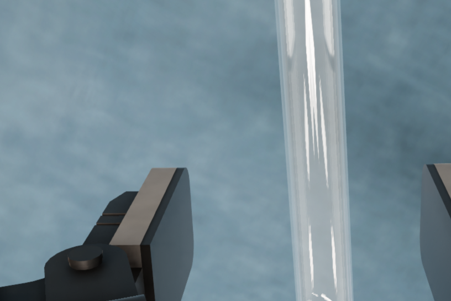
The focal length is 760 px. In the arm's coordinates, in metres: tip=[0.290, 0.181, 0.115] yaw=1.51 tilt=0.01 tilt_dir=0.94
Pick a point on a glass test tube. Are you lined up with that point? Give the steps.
Glass test tube: at (317, 7)
Where the gripper would land: (303, 103)
Gap right in the picture ≈ 0.004 m
Gap up in the picture ≈ 0.028 m
Picture right, in the arm's axes = (cos(yaw), sin(yaw)) = (cos(1.51), sin(1.51)) = (0.061, 0.998)
Picture up, in the arm's axes = (-sin(yaw), cos(yaw)) = (-0.998, 0.061)
Move = gap right × picture right + gap up × picture up = 0.004 × (0.061, 0.998) + 0.028 × (-0.998, 0.061) = (-0.028, 0.006) m
Target = tip + move = (0.290, 0.181) + (-0.028, 0.006) = (0.262, 0.187) m
Distance to move = √((-0.028)² + 0.006²) = 0.029 m
Lined up (within 0.02 m)? 0.029 ≥ 0.02, so no
